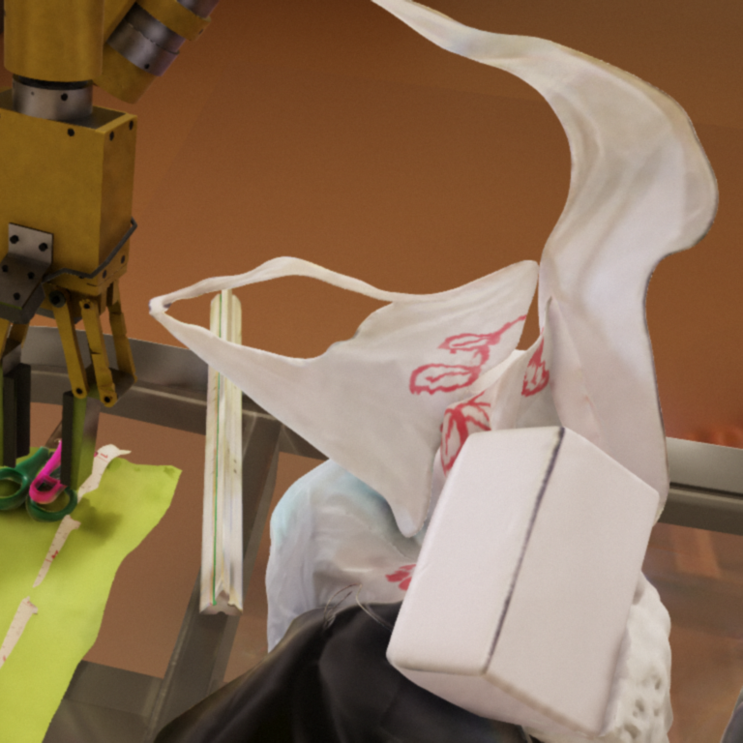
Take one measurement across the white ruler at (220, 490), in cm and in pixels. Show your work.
Real span: about 2.5 cm
Opposite edges: (204, 490), (241, 490)
Span in the image = 241 - 204 = 37 px
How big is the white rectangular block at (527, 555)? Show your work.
Real span: about 13.1 cm
Opposite edges: (487, 717), (560, 425)
Span in the image = sqrt((560 - 487)^2 + (717 - 425)^2) = 301 px
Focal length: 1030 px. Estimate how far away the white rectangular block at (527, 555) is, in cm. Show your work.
Distance = focal length * real span / span in the image = 1030 * 13.1 / 301 = 44.8 cm
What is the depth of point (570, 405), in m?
0.574
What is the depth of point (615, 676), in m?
0.448
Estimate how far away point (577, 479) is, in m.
0.453
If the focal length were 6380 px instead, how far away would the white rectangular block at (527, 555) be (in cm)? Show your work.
Distance = focal length * real span / span in the image = 6380 * 13.1 / 301 = 277.7 cm
